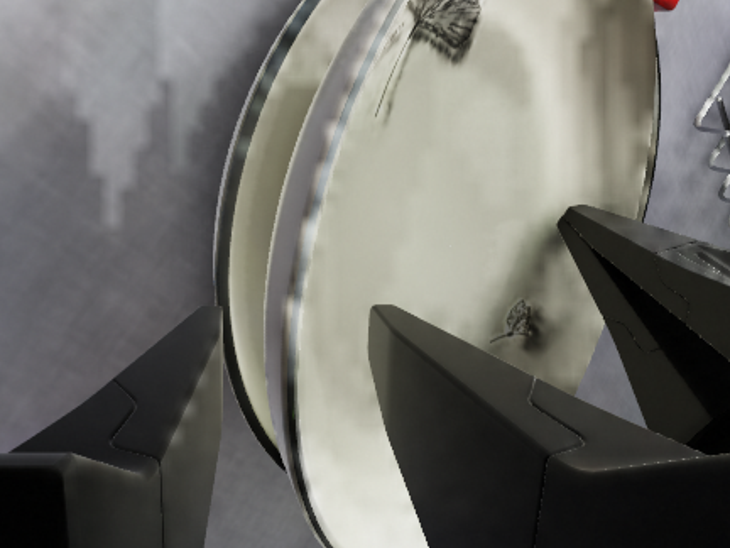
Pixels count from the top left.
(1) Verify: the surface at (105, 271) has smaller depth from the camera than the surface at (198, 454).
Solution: Nope
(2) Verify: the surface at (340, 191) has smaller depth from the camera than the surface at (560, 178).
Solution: Yep
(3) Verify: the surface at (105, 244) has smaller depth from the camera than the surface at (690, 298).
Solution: Yep
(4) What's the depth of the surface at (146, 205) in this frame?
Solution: The depth is 13.6 centimetres.
